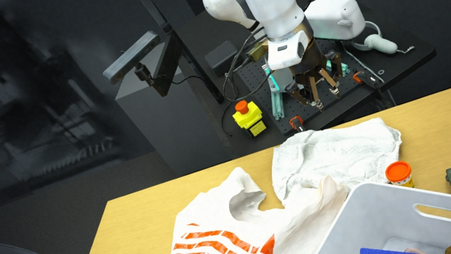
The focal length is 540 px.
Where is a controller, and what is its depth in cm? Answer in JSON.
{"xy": [372, 40], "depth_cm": 156.1}
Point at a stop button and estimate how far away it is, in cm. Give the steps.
Pixel: (250, 114)
Edges: (237, 103), (262, 132)
Apparent span = √((262 − 237)² + (132 − 103)²) = 38 px
Physical span ≈ 11.0 cm
Distance from the camera = focal length × physical span ÷ apparent span = 540 × 11.0 ÷ 38 = 156.3 cm
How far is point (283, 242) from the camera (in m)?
1.047
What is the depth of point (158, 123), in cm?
296.0
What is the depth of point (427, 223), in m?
0.944
